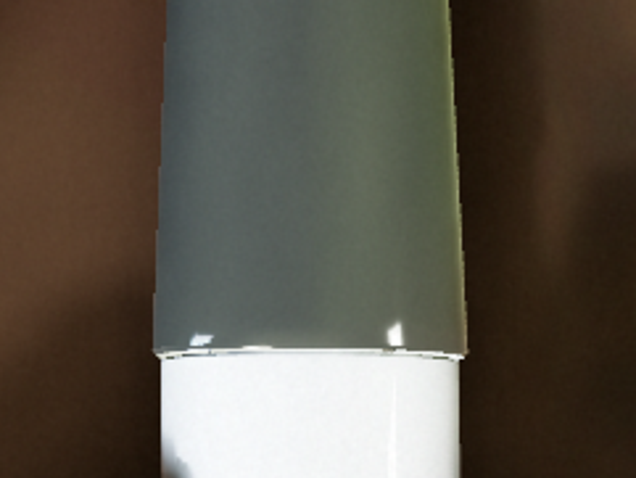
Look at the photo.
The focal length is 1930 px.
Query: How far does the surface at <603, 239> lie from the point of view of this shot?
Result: Close to 16.6cm.
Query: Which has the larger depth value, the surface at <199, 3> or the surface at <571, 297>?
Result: That would be the surface at <571, 297>.
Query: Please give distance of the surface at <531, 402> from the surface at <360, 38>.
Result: About 4.6cm, straight-line.
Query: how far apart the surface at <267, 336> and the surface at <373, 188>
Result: My estimate is 1.2cm.
